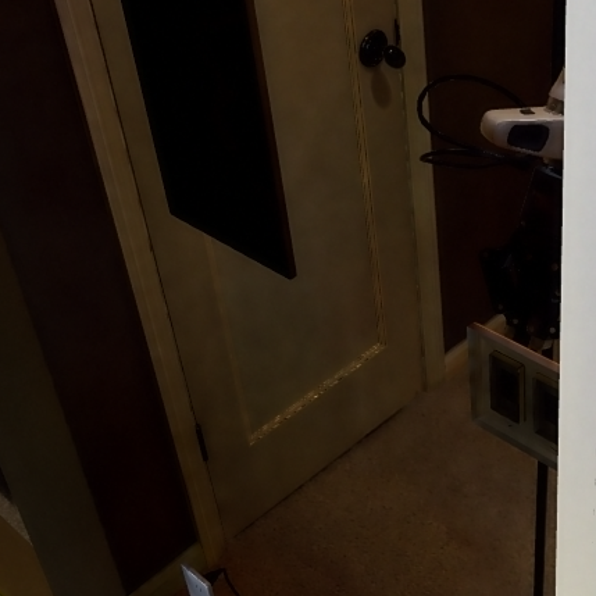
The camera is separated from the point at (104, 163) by 6.0 ft.
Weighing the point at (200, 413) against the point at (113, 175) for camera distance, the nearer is the point at (113, 175).
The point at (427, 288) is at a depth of 8.5 ft.
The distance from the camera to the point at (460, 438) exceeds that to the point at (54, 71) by 3.0 ft.
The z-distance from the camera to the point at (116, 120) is 6.0 ft.
